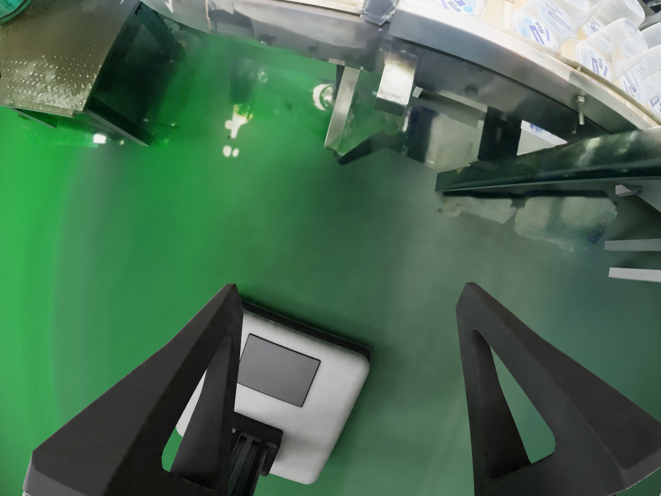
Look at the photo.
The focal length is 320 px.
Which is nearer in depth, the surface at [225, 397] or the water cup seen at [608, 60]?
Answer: The surface at [225, 397]
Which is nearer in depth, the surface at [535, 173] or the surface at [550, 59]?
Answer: The surface at [550, 59]
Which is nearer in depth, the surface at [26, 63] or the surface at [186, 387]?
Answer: The surface at [186, 387]
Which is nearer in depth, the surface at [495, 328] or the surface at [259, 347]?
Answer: The surface at [495, 328]
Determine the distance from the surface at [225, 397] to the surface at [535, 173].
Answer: Approximately 52.5 cm
